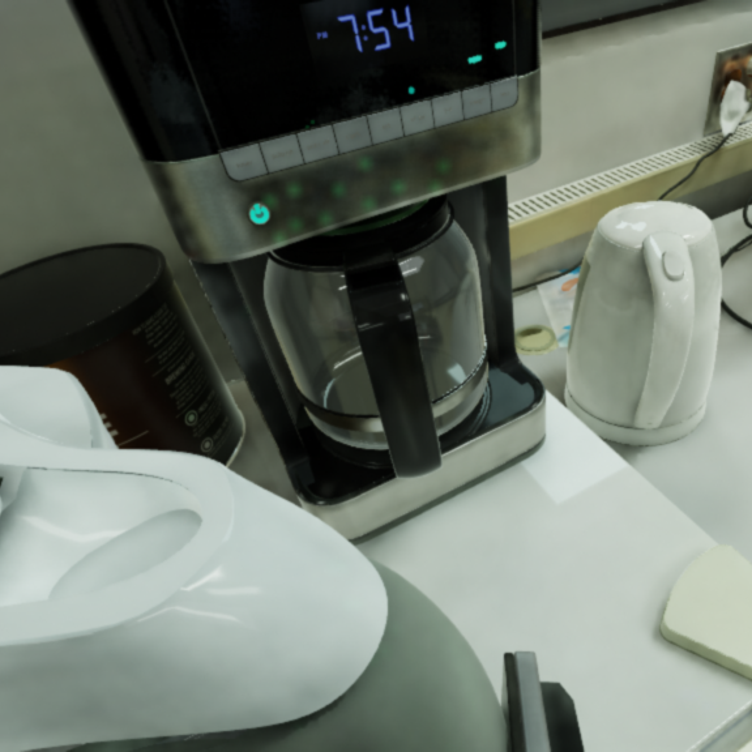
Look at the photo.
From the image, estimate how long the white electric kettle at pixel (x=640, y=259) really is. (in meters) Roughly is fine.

Probably 0.23 meters.

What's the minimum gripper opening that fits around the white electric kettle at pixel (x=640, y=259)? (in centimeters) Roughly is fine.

Roughly 14 centimeters.

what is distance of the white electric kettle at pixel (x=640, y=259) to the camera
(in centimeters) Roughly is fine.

It's about 49 centimeters away.

